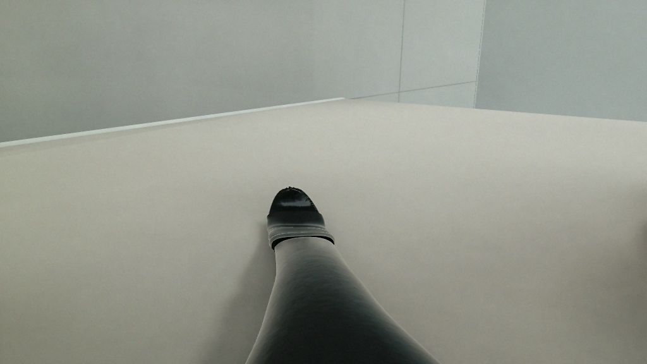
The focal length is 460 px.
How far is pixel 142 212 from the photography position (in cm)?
16.6

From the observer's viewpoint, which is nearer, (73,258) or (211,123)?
(73,258)

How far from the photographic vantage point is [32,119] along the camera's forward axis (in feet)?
0.941

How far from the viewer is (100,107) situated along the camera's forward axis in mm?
321

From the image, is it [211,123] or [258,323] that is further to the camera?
[211,123]

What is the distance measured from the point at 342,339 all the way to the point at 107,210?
0.476 feet

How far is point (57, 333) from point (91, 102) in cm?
25.9

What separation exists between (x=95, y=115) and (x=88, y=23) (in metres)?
0.061

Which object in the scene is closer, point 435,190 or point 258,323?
point 258,323

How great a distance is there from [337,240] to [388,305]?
0.039 metres

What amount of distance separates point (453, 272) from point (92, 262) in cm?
9.8

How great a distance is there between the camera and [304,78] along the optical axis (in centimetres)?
51.0

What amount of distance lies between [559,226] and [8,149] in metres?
0.284

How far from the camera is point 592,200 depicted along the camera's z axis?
186 millimetres

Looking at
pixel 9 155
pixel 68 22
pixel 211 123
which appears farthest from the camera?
pixel 211 123

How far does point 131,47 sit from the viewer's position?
0.333 metres

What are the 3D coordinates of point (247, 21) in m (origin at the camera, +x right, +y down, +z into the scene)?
(-0.070, -0.148, 0.424)

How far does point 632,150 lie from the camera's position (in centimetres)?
28.6

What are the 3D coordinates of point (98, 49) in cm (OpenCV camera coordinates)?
(-15.3, -9.0, 31.4)

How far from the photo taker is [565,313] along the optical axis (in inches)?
4.10

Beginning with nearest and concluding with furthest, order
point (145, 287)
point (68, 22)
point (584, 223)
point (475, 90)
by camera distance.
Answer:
point (145, 287) → point (584, 223) → point (68, 22) → point (475, 90)

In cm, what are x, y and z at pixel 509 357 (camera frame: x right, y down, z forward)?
(3.6, 3.4, 8.9)

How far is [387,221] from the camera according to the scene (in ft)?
0.523
